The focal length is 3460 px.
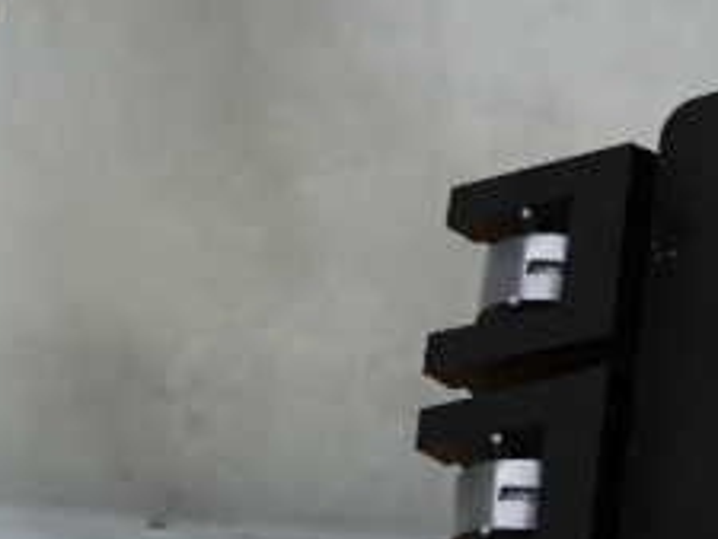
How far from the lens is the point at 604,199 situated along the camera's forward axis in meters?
0.431

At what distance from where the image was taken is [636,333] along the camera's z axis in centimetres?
42.5

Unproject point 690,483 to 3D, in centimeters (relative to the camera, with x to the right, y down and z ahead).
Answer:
(3.9, 2.5, 40.8)

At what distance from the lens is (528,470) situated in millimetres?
427

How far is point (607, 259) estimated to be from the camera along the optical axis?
0.427 meters

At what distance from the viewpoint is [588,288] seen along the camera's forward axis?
42.7 cm

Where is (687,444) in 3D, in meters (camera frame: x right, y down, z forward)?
(0.039, 0.021, 0.411)

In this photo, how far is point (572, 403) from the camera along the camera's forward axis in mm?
421

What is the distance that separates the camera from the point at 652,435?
416 mm

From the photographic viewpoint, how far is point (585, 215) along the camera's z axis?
0.433m

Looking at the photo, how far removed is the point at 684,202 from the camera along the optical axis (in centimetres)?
42.8
